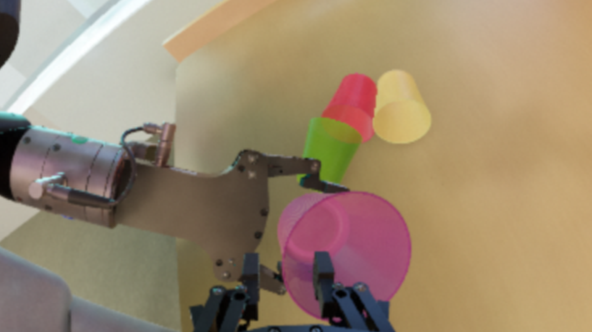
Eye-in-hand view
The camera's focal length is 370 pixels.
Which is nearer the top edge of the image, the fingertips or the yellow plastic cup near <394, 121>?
the yellow plastic cup near <394, 121>
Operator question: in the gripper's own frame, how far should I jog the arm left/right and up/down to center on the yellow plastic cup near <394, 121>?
right: 16.7 cm, down: 1.8 cm
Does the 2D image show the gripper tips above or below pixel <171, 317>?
above
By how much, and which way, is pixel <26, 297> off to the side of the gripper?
left: 29.1 cm
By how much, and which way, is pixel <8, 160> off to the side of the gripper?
left: 17.6 cm
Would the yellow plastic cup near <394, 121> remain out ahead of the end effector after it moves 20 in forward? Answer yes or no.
no
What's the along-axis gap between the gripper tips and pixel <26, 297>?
11.4 cm
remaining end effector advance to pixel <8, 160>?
4.1 cm
